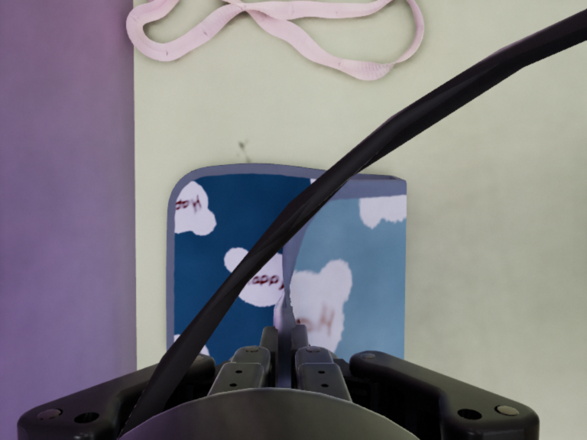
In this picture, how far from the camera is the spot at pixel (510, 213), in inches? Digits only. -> 14.8
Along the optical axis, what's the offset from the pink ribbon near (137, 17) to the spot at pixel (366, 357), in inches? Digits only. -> -10.0
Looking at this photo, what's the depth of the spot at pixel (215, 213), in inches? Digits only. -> 16.2
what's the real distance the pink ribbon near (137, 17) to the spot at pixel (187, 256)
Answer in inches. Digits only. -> 8.6
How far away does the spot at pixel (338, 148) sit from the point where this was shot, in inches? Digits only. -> 15.6
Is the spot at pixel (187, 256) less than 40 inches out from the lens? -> yes
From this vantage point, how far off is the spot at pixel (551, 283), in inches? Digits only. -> 14.7
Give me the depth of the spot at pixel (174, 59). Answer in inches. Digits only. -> 16.1
